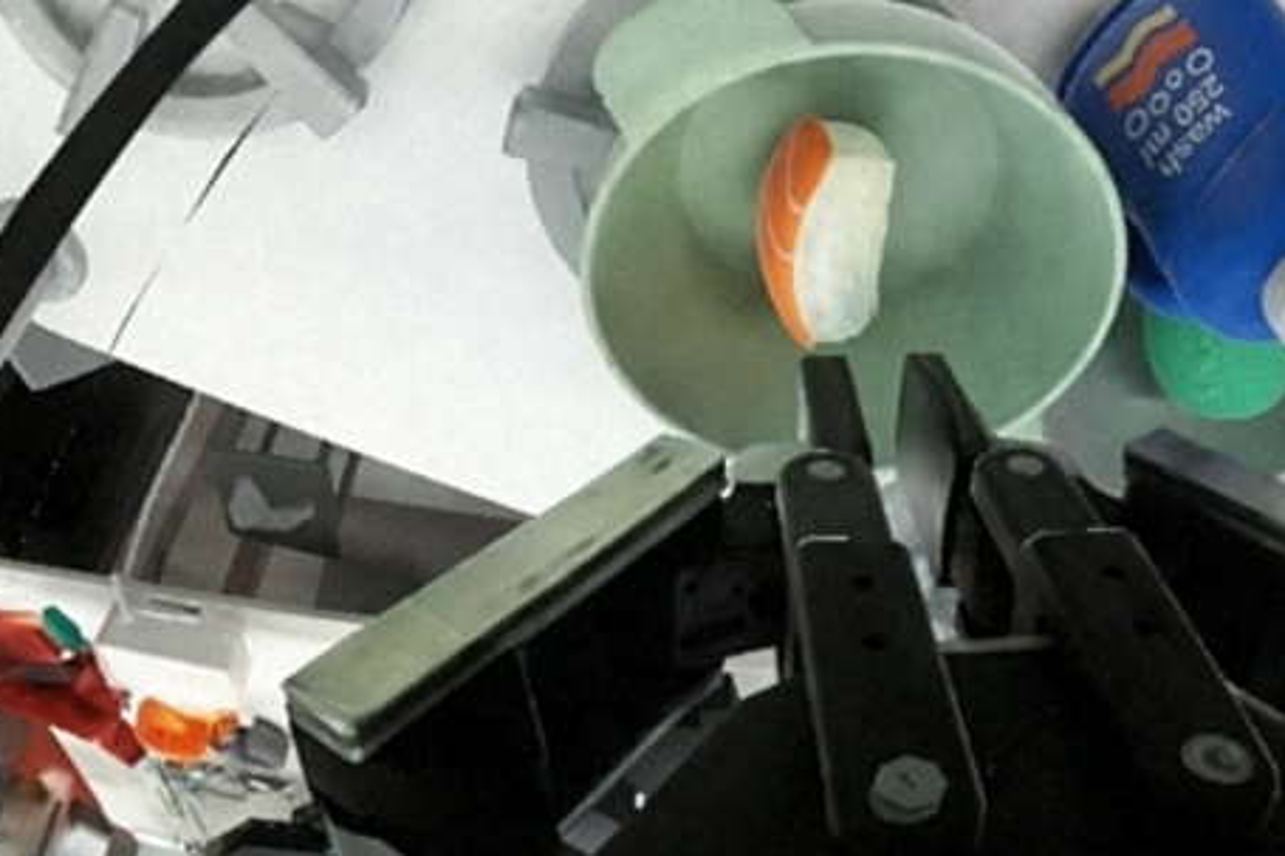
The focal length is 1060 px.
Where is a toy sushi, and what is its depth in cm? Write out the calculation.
Pixel: (843, 176)
Opposite edges: (806, 347), (834, 121)
Size in pixels = sqrt((834 - 806)^2 + (347 - 121)^2) = 228 px
Real size ≈ 5.4 cm
Depth = focal length * real size / size in pixels = 1060 * 5.4 / 228 = 25.1 cm
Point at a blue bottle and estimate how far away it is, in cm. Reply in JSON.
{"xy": [1246, 159], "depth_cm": 19.5}
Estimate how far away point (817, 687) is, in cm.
8.6
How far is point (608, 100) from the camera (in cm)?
19.4
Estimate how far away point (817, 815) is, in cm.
7.9
